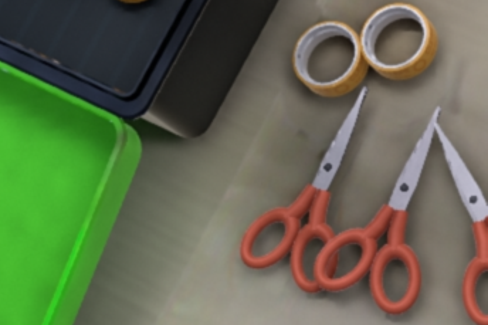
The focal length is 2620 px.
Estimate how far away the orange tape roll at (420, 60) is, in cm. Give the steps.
Physical size ~ 3.7 cm
Opposite edges: (371, 14), (425, 68)
Size in the image = sqrt((425 - 371)**2 + (68 - 14)**2) = 76 px
Distance from the camera = focal length * physical size / size in the image = 2620 * 3.7 / 76 = 127.6 cm
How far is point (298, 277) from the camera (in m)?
1.229
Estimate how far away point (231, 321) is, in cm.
124.5
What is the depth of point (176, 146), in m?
1.292
